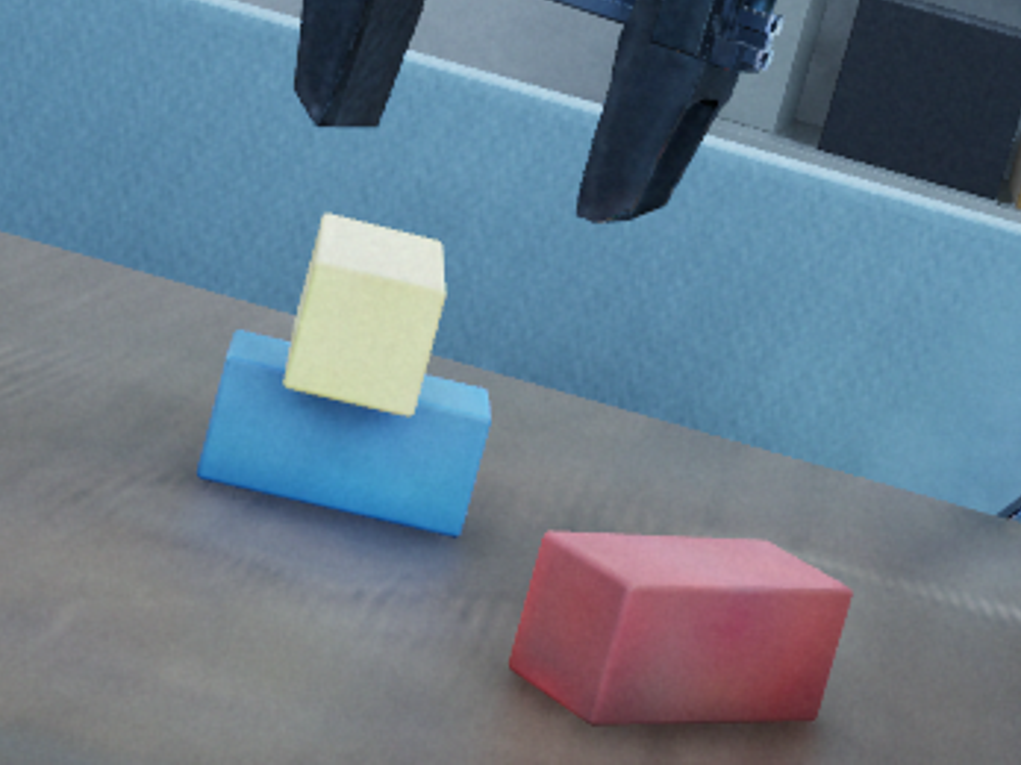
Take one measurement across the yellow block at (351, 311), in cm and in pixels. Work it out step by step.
Real span ≈ 3.0 cm
Edge pixels: (300, 299), (434, 332)
Span in pixels = √((434 - 300)² + (332 - 299)²) = 138 px
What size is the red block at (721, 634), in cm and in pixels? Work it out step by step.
Real span ≈ 6.7 cm
Edge pixels: (518, 626), (838, 639)
Span in pixels = √((838 - 518)² + (639 - 626)²) = 320 px
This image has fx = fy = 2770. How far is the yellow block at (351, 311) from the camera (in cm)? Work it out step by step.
Depth = focal length · real span / span in pixels = 2770 · 3.0 / 138 = 60.2 cm
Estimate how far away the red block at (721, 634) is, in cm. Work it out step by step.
Depth = focal length · real span / span in pixels = 2770 · 6.7 / 320 = 58.0 cm
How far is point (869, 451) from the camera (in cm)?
101.9
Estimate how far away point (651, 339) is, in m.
1.02
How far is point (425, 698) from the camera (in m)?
0.52
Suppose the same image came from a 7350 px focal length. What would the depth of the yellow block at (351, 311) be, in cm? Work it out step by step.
Depth = focal length · real span / span in pixels = 7350 · 3.0 / 138 = 159.8 cm
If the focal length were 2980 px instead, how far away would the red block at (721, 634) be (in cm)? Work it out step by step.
Depth = focal length · real span / span in pixels = 2980 · 6.7 / 320 = 62.4 cm
